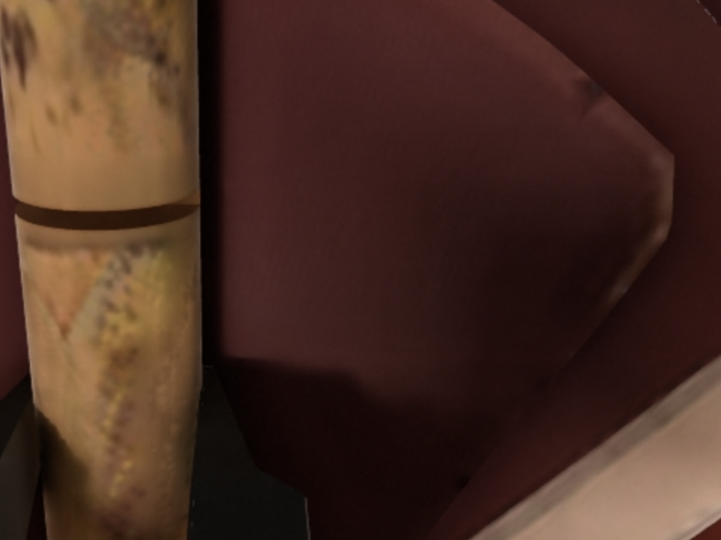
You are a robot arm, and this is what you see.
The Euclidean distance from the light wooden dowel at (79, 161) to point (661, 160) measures 79 mm.
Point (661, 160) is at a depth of 118 mm.
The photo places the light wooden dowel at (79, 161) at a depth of 85 mm.
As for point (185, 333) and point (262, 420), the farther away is point (262, 420).
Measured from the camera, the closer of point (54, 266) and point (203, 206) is point (54, 266).
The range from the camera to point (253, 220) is 114 mm.
